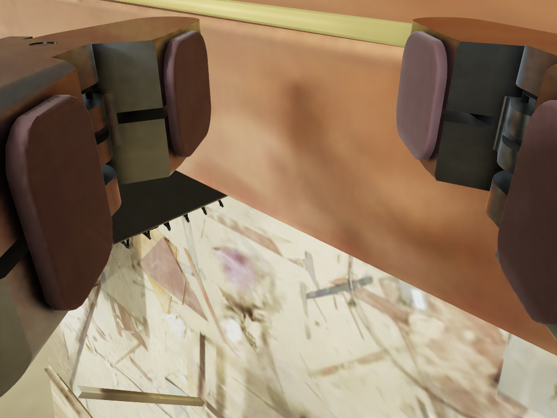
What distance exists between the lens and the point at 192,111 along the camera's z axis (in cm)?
12.3

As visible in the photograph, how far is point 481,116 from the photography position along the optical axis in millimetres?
107

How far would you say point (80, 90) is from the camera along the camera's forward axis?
0.244 ft

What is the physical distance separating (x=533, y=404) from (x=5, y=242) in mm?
1454

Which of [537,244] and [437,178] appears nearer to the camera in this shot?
[537,244]

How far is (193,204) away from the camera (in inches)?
35.97

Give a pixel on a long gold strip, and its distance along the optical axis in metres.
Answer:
(377, 27), 0.191 metres

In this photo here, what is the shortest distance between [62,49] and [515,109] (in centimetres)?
8.6

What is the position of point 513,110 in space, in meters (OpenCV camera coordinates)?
(0.046, -0.019, 0.091)

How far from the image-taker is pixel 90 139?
0.073 m

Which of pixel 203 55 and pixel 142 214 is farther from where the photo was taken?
pixel 142 214

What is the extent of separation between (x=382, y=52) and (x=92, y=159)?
15.3cm

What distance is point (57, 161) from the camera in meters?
0.062

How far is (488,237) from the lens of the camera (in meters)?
0.191

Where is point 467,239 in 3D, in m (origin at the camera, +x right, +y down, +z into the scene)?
(0.081, 0.013, 0.198)

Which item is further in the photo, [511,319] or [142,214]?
[142,214]

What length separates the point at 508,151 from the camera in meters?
0.093

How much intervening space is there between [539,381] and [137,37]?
54.21 inches
